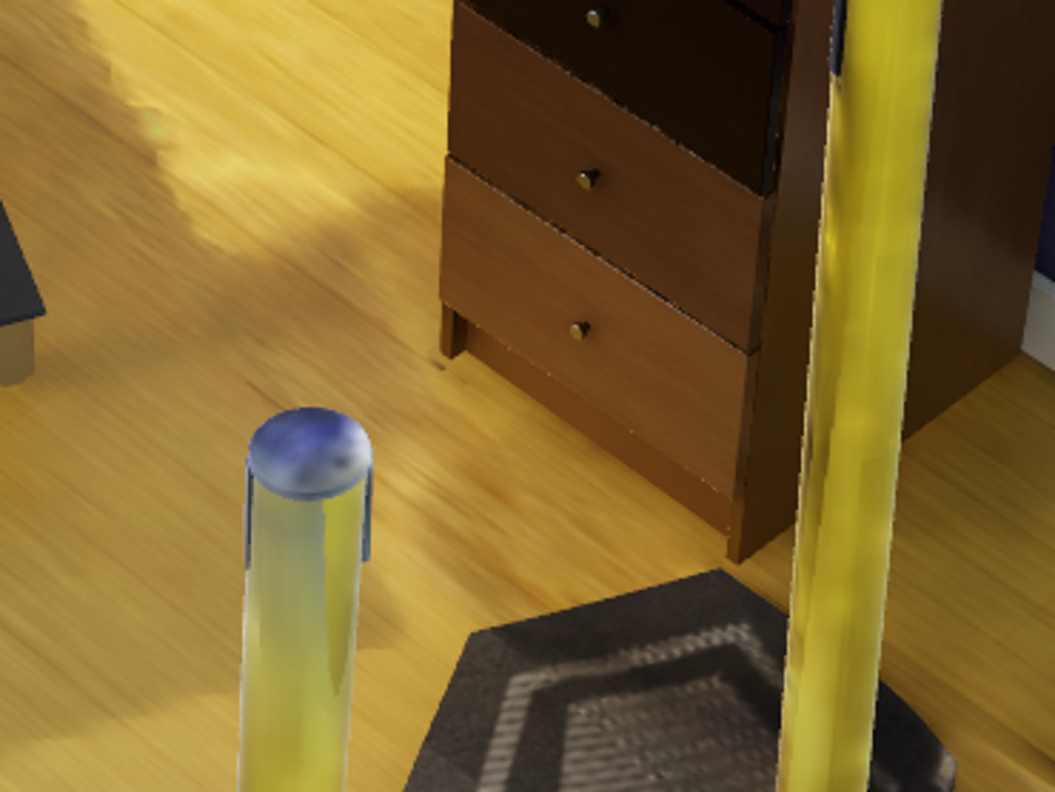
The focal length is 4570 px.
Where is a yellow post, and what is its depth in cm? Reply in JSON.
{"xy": [879, 237], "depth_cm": 313.2}
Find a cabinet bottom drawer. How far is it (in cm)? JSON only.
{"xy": [563, 306], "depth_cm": 395.5}
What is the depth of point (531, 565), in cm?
397.0
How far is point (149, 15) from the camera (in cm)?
451.0
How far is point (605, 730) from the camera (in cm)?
378.6
